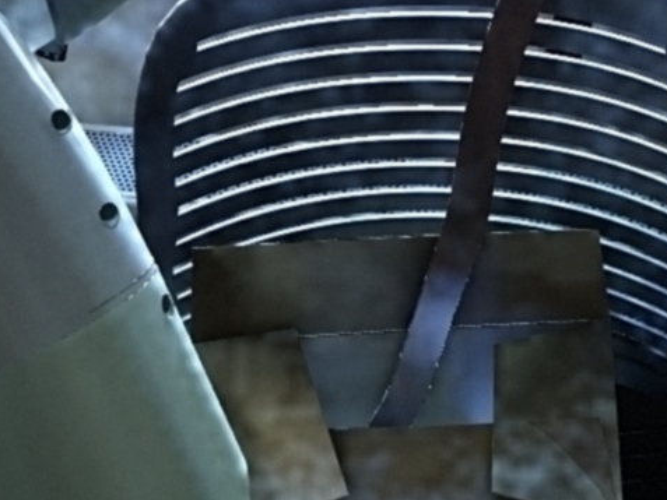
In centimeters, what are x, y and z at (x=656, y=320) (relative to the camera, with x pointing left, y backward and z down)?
(-26.4, -140.0, 5.8)

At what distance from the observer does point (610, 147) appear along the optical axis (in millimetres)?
1331

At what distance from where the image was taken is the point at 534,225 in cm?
140.2

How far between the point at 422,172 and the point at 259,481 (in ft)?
0.931

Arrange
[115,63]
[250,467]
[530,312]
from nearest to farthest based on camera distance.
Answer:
[250,467] < [530,312] < [115,63]

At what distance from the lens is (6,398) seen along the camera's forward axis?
46.1 cm

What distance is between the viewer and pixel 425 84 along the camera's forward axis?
4.419ft

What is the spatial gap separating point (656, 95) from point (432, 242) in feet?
0.678

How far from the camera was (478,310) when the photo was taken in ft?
4.590

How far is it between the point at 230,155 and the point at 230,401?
19.3 cm

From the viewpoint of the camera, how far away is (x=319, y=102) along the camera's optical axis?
1.351m

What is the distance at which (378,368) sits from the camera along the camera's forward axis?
144.3 centimetres

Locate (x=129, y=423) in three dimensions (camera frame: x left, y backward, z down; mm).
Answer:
(56, -476, 48)

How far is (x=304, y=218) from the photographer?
1.404 metres

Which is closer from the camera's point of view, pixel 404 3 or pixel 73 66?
pixel 404 3

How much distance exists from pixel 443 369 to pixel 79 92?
16.89 inches

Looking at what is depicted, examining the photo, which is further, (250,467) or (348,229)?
(348,229)

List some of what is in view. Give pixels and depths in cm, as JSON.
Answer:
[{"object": "dark brown belt", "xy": [453, 259], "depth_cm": 134.4}]
